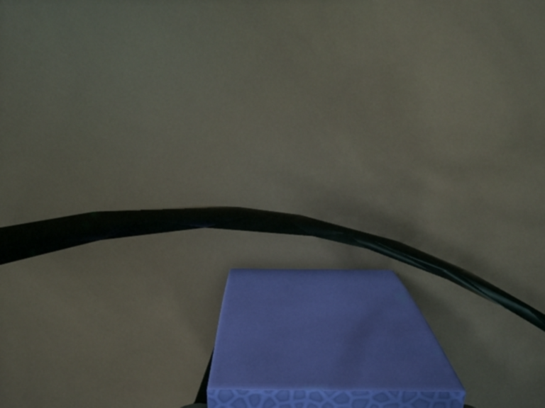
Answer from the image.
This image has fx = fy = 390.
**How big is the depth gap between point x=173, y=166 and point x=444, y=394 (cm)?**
4.4

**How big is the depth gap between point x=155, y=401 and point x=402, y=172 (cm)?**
3.0

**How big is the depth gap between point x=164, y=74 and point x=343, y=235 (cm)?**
3.0

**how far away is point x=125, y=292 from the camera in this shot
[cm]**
14.9

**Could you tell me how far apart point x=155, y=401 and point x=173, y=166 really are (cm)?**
10.1

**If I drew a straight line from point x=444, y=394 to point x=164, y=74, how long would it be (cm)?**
11.7

